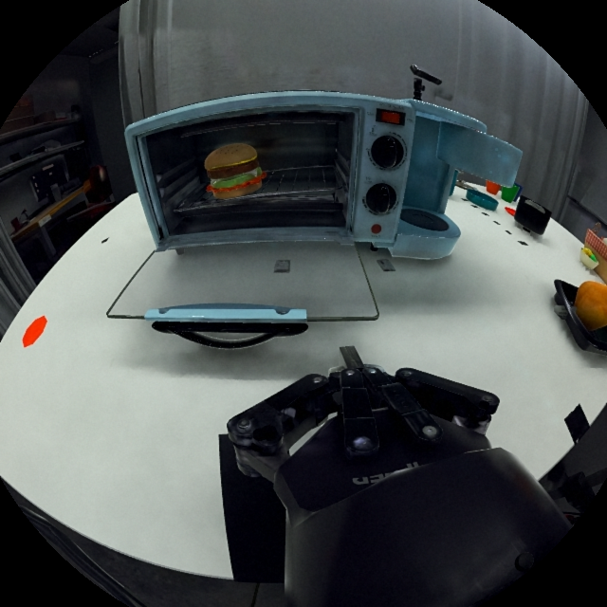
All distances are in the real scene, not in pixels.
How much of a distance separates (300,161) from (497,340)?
38.2cm

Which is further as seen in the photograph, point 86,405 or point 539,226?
point 539,226

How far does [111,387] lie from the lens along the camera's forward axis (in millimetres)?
169

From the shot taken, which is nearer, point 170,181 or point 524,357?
point 524,357

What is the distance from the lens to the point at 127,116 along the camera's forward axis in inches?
25.72

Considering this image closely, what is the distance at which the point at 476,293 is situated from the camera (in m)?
0.261

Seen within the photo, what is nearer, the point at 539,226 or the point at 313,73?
the point at 539,226

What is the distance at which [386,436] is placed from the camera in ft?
0.254

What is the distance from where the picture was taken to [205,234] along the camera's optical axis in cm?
27.9

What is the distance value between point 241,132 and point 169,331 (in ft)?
1.069

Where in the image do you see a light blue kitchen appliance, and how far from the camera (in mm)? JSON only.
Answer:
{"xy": [337, 200], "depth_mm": 362}

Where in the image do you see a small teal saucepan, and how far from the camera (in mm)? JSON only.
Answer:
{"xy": [485, 201], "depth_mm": 518}

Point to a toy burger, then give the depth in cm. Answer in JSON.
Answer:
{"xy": [223, 164], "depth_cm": 23.5}

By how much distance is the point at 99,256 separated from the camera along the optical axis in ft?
1.152

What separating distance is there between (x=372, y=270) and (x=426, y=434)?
244 mm

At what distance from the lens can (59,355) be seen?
0.186m

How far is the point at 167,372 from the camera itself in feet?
0.615

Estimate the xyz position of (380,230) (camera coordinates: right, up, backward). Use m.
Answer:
(0.094, 0.088, -0.273)

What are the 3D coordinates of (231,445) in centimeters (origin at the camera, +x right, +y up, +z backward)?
(-5.1, -10.1, -14.6)

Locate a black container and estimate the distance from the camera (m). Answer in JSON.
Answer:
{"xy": [531, 219], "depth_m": 0.411}

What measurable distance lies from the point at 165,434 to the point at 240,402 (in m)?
0.068
